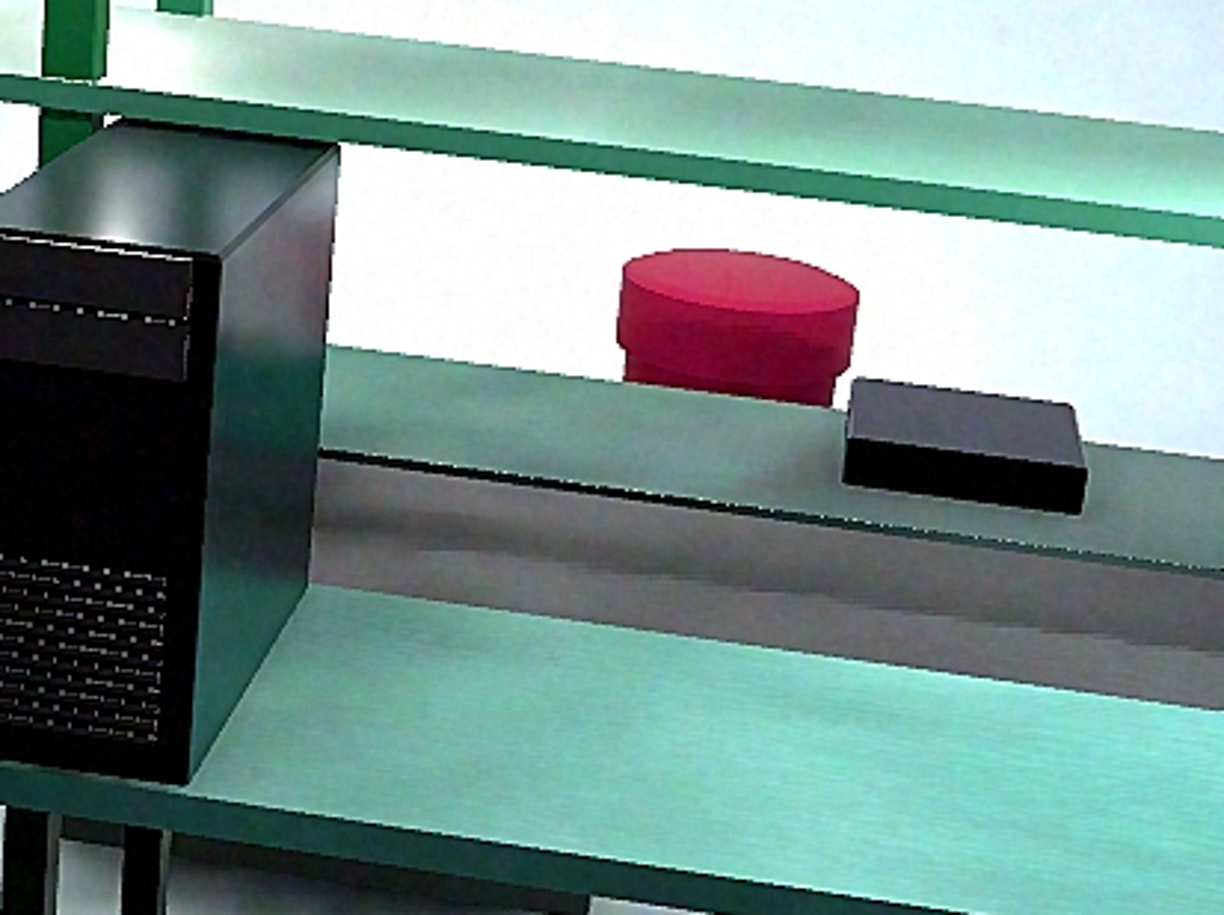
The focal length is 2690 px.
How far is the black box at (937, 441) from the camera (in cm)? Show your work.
Actual size: about 24.3 cm
Edge pixels: (845, 429), (1087, 461)
Size in the image = sqrt((1087 - 845)^2 + (461 - 429)^2) = 244 px
Distance from the camera = focal length * actual size / size in the image = 2690 * 24.3 / 244 = 267.9 cm
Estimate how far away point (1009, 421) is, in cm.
280.5
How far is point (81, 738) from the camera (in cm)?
191.0
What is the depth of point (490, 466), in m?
2.669
